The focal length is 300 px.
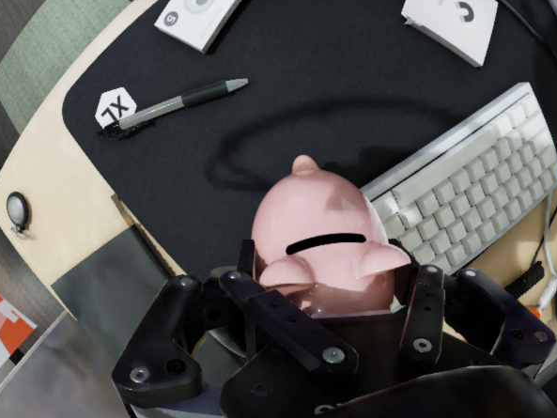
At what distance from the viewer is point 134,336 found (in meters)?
0.076

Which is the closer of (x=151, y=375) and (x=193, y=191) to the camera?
(x=151, y=375)

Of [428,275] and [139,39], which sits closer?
[428,275]

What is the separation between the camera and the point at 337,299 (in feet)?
0.357

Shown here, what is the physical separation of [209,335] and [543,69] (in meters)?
0.483

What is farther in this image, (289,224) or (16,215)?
(16,215)

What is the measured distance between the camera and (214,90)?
0.222 meters

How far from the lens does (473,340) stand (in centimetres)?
10.0

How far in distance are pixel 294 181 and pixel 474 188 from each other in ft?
0.587

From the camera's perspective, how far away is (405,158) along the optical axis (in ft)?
0.828

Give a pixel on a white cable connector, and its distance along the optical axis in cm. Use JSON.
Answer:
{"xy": [546, 301], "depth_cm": 30.4}

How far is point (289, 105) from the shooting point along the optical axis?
0.780 ft

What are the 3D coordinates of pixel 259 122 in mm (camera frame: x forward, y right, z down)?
(241, -16, -72)

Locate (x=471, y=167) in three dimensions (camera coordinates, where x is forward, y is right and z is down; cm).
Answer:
(22.2, 16.9, -3.6)

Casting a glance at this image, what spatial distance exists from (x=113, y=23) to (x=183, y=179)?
16.7 cm

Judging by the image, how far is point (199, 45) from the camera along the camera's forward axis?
207 millimetres

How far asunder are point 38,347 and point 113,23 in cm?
43.8

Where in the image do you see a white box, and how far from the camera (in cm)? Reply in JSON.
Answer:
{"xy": [192, 8], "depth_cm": 19.6}

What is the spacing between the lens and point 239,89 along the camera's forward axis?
0.763ft
